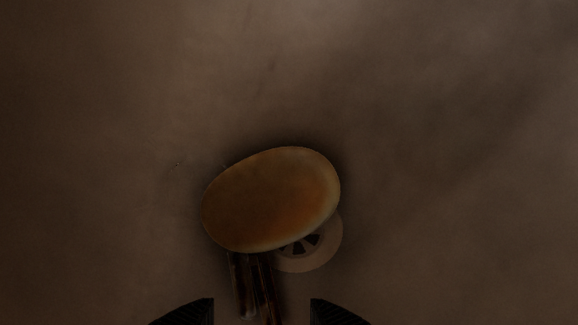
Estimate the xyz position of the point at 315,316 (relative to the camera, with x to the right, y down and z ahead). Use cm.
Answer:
(1.3, 7.6, 15.4)

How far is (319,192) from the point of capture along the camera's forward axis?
0.17m

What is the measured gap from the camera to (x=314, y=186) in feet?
0.54

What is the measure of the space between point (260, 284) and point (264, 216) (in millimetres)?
49

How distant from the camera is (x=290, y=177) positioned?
0.528 feet

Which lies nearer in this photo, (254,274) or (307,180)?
(307,180)

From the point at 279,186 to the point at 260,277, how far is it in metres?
0.06

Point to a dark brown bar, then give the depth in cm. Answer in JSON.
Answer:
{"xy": [238, 262], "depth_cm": 18.3}

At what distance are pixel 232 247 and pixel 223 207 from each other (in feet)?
0.09

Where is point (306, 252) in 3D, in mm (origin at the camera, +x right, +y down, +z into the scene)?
(11, 55, 193)

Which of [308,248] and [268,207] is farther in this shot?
[308,248]

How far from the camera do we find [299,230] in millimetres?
171

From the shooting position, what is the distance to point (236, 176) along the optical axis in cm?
16.3

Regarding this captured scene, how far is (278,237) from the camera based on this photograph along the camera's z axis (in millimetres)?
171

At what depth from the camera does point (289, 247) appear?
19.2 centimetres

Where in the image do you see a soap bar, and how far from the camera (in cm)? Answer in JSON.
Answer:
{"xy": [257, 187], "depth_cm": 16.2}

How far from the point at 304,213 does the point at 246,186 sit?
3.3 cm

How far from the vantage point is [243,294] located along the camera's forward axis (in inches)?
7.43

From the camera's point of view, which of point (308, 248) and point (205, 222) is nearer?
point (205, 222)
